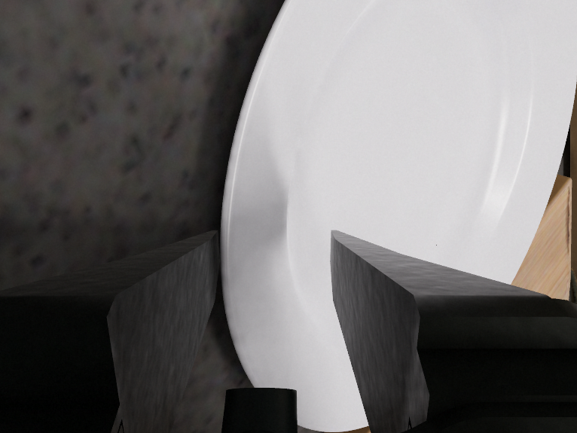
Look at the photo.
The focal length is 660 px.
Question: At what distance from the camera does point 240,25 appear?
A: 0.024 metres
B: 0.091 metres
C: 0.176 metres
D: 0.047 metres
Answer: C

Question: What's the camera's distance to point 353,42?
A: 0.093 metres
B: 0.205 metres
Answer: B

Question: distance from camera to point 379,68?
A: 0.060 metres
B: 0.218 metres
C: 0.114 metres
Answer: B

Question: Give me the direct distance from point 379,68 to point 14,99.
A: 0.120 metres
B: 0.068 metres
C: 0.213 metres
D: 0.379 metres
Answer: A

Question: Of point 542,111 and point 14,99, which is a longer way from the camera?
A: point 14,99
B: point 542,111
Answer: B

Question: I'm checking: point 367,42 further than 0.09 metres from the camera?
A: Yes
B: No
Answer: A

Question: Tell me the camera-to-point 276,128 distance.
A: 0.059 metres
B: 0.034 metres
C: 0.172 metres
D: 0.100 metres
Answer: C

